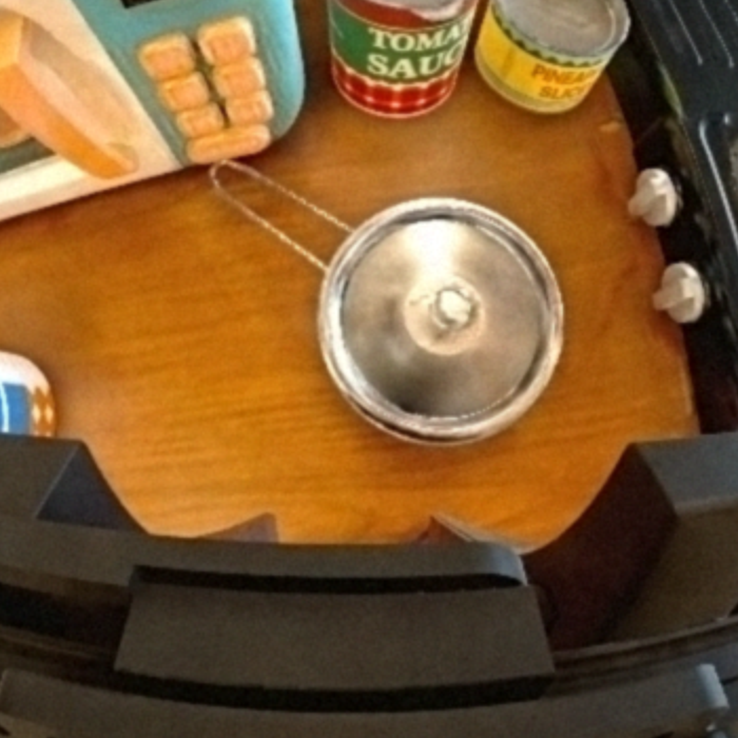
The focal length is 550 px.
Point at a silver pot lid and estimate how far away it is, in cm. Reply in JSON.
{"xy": [452, 311], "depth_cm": 20.0}
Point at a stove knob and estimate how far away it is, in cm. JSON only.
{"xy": [688, 306], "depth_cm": 22.4}
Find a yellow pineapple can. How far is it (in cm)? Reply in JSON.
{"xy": [551, 45], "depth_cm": 21.0}
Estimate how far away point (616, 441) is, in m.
0.24
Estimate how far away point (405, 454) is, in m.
0.23
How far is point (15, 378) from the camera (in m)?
0.21
